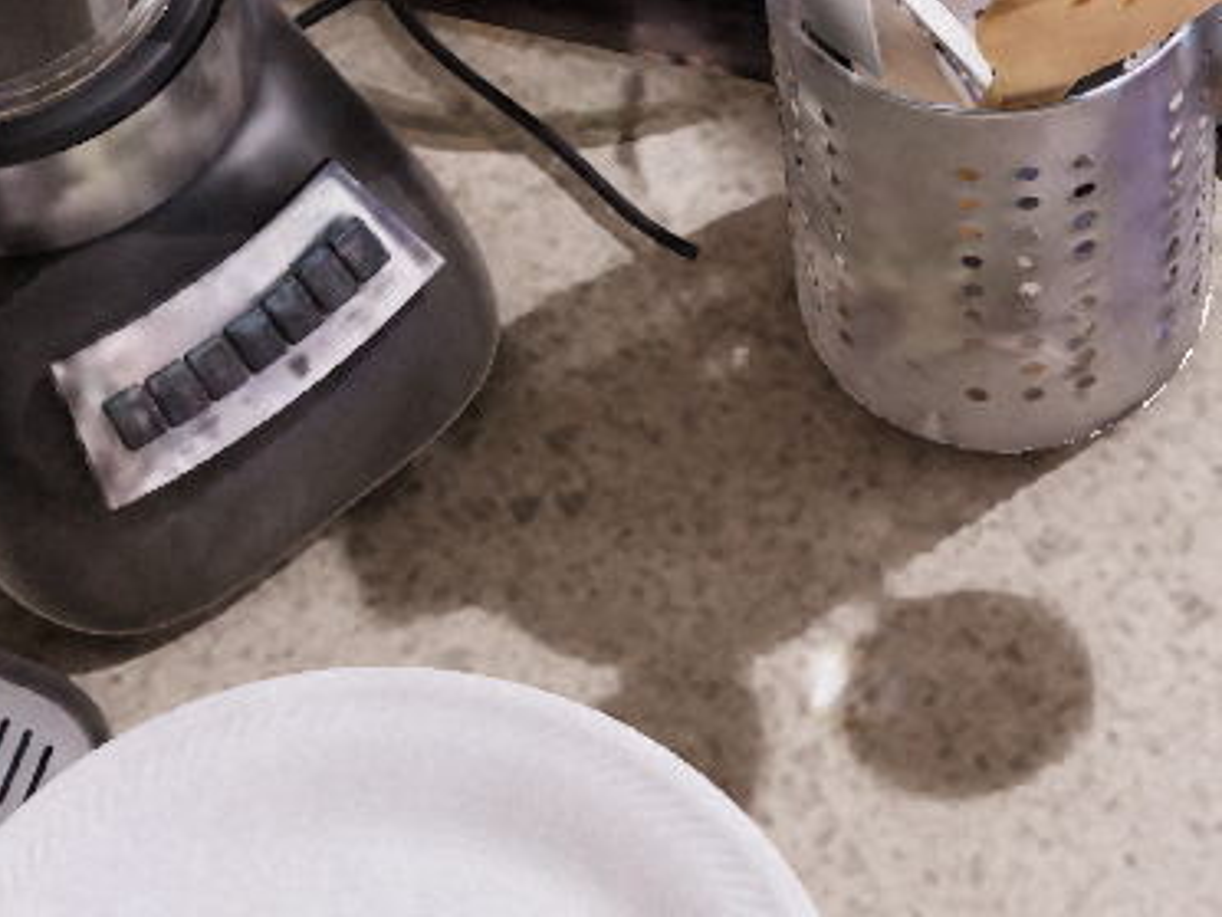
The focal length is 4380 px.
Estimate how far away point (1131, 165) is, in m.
1.128
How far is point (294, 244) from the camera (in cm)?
121.0
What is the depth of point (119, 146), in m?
1.177
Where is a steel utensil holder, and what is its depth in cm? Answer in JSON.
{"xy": [914, 271], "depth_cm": 116.8}
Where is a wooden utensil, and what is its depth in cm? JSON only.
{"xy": [1065, 21], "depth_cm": 102.4}
